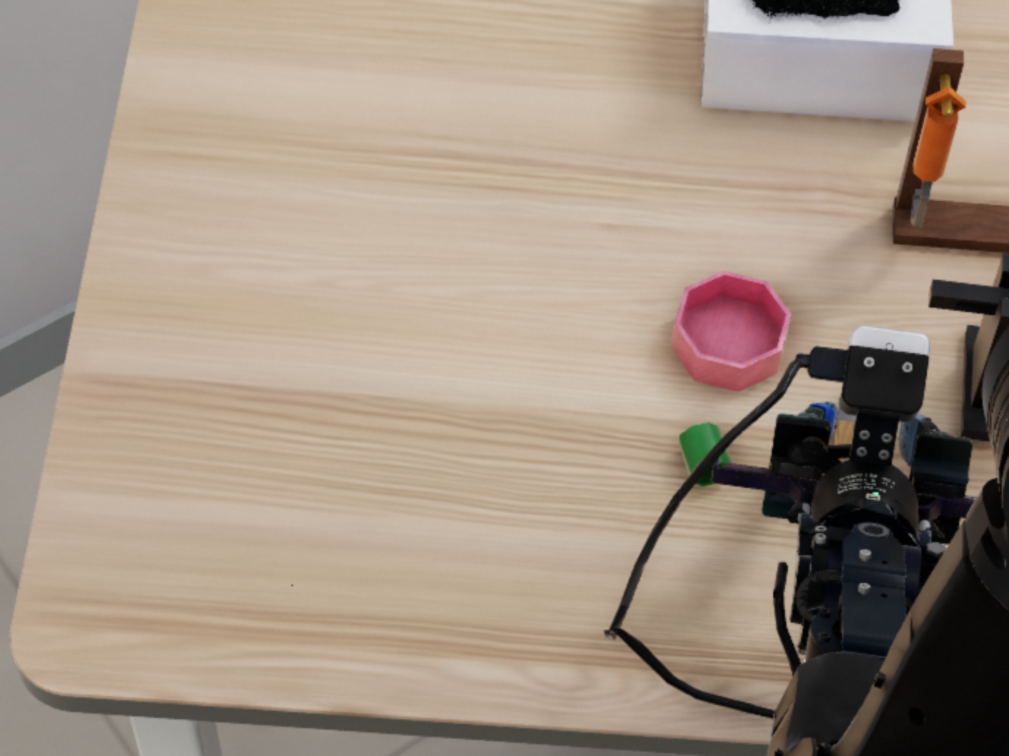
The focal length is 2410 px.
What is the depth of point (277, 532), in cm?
137.1
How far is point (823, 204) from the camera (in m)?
1.525
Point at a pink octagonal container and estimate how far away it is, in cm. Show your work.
Location: (715, 337)
Endpoints: (716, 386), (744, 275)
Size in pixels = √((744 - 716)² + (386 - 275)²) = 114 px
Actual size ≈ 7.1 cm
Distance from the camera = focal length × actual size / size in pixels = 2410 × 7.1 / 114 = 150.1 cm
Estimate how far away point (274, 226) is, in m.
1.490
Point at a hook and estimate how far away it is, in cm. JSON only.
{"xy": [939, 126], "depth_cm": 139.9}
